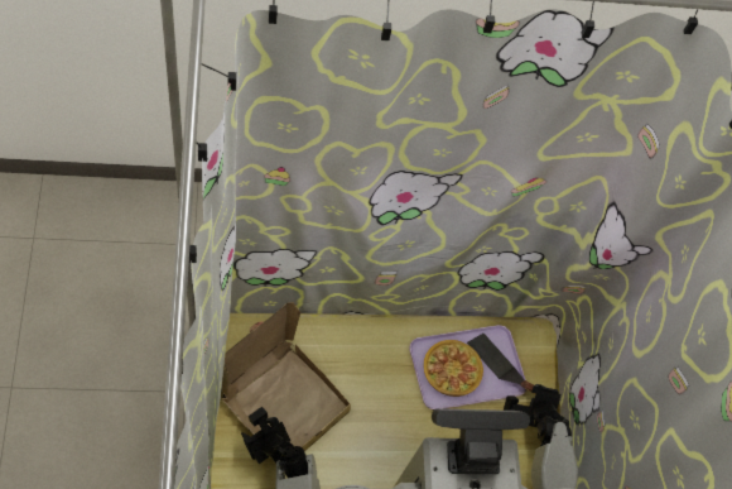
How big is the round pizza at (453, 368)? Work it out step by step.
Actual size ≈ 16.8 cm
Edges: (431, 346), (474, 389)
Size in pixels = √((474 - 431)² + (389 - 346)²) = 61 px
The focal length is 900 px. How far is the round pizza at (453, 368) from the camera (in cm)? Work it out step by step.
Depth = focal length · actual size / size in pixels = 900 · 16.8 / 61 = 247.9 cm
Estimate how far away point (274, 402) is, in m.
2.443
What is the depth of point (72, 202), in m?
3.482
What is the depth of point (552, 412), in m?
2.294
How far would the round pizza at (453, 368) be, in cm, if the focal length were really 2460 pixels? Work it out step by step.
Depth = focal length · actual size / size in pixels = 2460 · 16.8 / 61 = 677.5 cm
